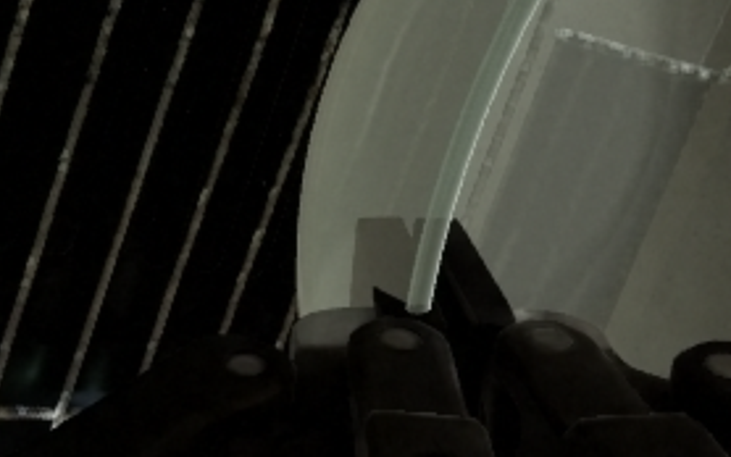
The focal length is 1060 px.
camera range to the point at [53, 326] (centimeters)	34.4
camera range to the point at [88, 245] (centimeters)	34.1
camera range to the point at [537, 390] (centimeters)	11.7
